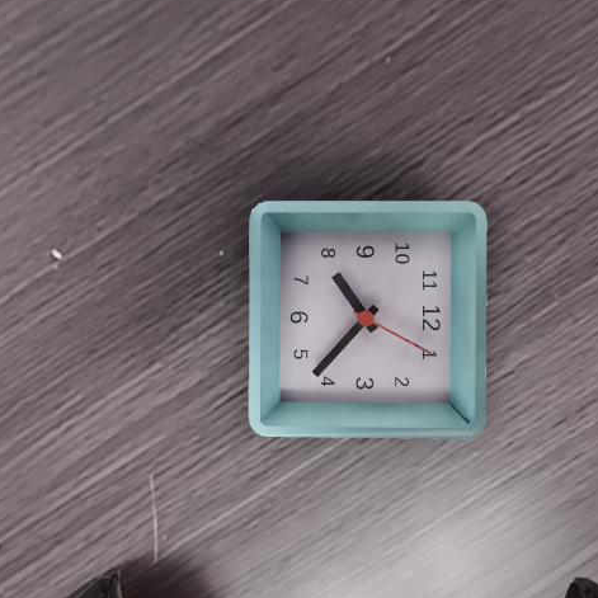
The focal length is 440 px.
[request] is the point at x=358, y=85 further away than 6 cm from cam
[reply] yes
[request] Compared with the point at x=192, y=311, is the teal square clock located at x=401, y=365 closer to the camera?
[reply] yes
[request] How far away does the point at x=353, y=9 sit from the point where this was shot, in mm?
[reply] ~138 mm
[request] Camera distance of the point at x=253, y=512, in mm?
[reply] ~145 mm
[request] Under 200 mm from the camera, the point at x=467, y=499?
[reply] yes
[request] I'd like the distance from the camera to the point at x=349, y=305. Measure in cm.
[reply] ~11.8 cm
